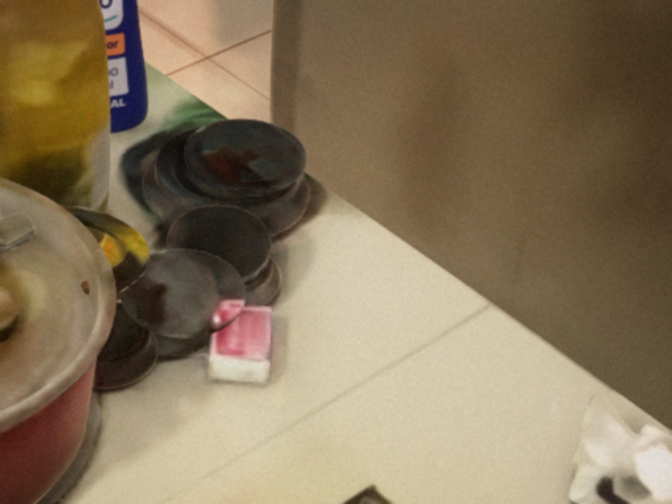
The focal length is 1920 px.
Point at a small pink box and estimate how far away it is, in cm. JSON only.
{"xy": [232, 352], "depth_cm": 110.4}
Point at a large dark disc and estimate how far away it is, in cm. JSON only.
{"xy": [256, 142], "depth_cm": 125.0}
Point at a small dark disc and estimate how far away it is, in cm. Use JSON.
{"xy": [172, 285], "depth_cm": 113.3}
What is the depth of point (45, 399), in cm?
94.2
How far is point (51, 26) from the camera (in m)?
1.06
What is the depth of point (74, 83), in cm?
108.4
